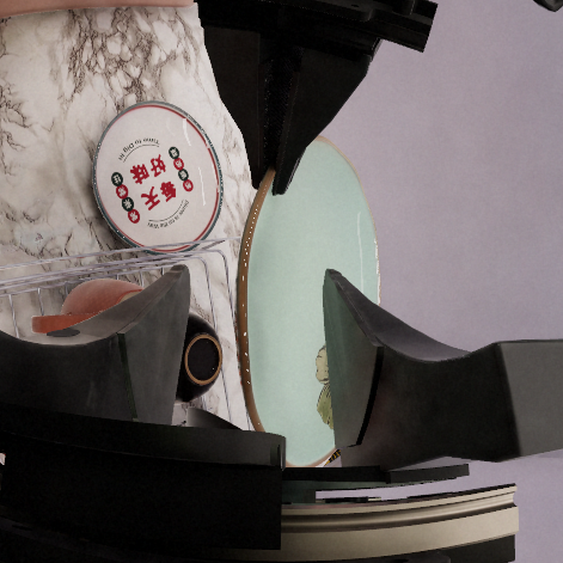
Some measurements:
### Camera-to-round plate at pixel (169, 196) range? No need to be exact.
46 cm

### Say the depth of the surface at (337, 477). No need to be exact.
7 cm

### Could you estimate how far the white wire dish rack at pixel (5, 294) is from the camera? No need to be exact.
28 cm

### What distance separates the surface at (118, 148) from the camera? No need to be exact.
40 cm

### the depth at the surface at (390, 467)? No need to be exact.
7 cm

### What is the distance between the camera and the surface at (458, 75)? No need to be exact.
51 cm

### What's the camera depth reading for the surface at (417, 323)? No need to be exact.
69 cm

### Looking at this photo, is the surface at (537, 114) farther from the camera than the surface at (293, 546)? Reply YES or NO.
YES

